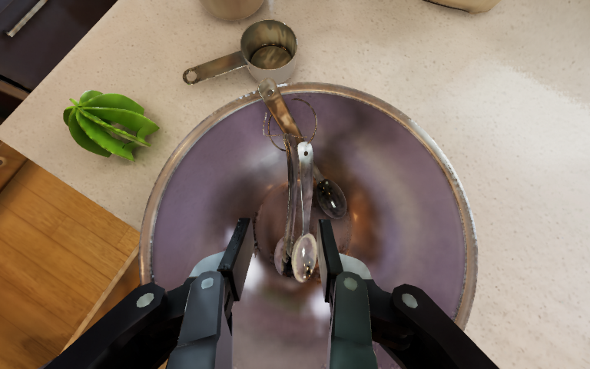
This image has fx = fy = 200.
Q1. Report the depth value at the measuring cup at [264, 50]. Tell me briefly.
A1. The measuring cup at [264, 50] sits 219 millimeters from the camera.

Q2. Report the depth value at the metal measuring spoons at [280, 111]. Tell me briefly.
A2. The metal measuring spoons at [280, 111] sits 132 millimeters from the camera.

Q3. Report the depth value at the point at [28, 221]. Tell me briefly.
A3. The point at [28, 221] sits 1048 millimeters from the camera.

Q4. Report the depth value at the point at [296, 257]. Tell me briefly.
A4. The point at [296, 257] sits 176 millimeters from the camera.

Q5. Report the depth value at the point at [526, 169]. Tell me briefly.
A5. The point at [526, 169] sits 207 millimeters from the camera.

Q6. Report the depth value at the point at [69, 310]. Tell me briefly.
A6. The point at [69, 310] sits 987 millimeters from the camera.

